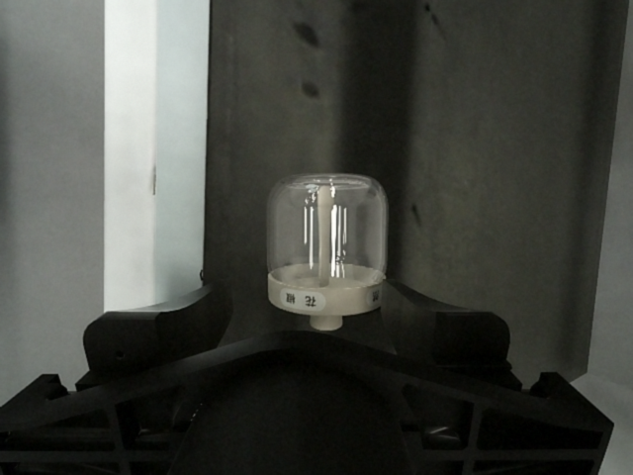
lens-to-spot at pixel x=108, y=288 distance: 17 centimeters.
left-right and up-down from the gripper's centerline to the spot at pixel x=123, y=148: Left: 11 centimeters / up: 8 centimeters.
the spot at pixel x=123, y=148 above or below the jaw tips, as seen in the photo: Above.
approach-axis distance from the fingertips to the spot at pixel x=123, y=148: 3 centimeters.
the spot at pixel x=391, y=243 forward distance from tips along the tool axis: 12 centimeters.
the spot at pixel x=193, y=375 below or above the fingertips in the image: Below.
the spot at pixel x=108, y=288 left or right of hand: Left.
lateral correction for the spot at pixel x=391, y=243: Right.
